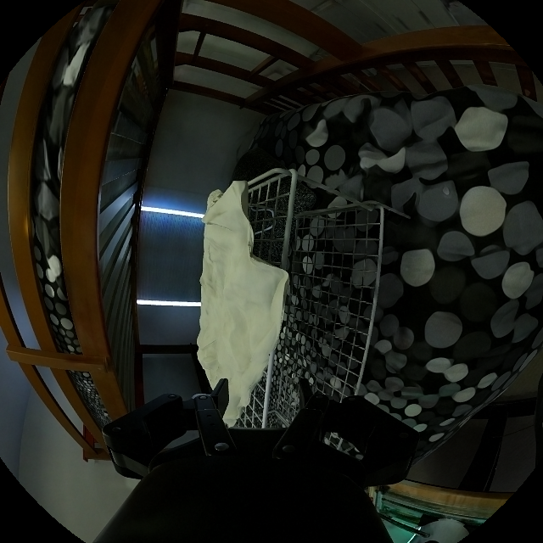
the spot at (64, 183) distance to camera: 29.8 cm
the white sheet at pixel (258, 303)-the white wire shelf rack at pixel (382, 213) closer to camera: The white sheet
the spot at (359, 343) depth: 53.5 cm
